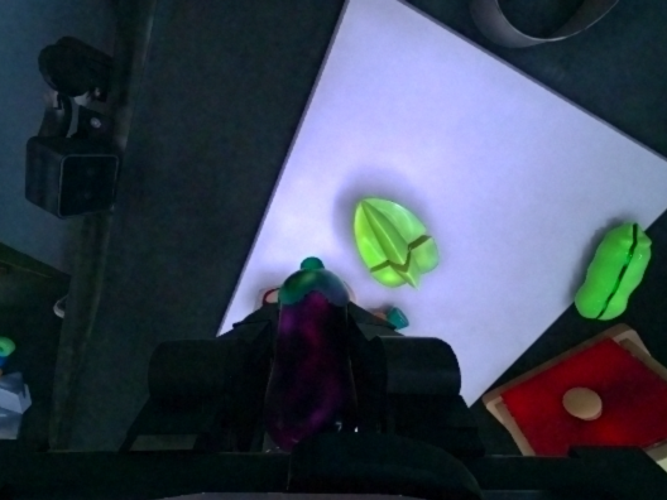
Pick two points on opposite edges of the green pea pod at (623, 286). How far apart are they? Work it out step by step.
Real span ~ 7.1 cm
Edge pixels: (611, 319), (644, 233)
Apparent span = sqrt((644 - 611)**2 + (319 - 233)**2) = 92 px
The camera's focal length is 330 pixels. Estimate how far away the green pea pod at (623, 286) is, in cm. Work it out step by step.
Distance from the camera = focal length * real span / apparent span = 330 * 7.1 / 92 = 25.5 cm
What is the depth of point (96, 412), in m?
0.380
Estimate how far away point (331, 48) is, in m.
0.205
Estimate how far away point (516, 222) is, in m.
0.257
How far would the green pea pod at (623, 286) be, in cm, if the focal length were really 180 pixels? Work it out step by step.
Distance from the camera = focal length * real span / apparent span = 180 * 7.1 / 92 = 13.9 cm
